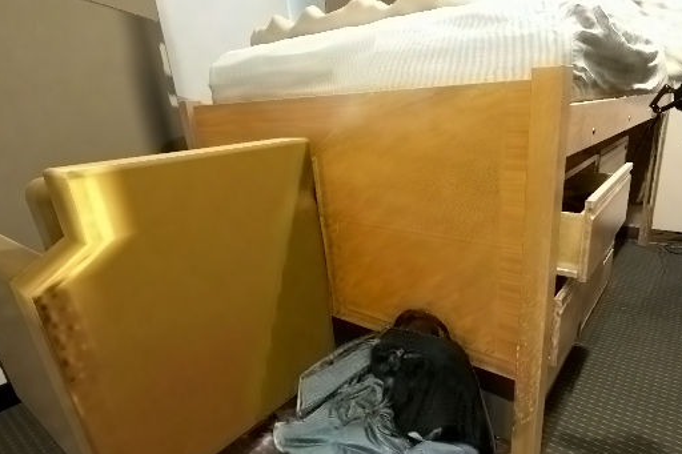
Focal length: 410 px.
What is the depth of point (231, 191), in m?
1.009
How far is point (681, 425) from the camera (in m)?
1.247
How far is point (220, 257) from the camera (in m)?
1.014
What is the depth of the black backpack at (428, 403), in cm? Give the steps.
Physical span ≈ 26.6 cm
Edge pixels: (395, 418), (478, 381)
Span in the image = √((478 − 395)² + (418 − 381)²) = 91 px
Distance from the camera = focal length × physical span ÷ span in the image = 410 × 26.6 ÷ 91 = 119.8 cm
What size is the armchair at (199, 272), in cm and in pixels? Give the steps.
Physical span ≈ 100.7 cm
Edge pixels: (14, 389), (316, 200)
Span in the image = √((316 − 14)² + (389 − 200)²) = 356 px
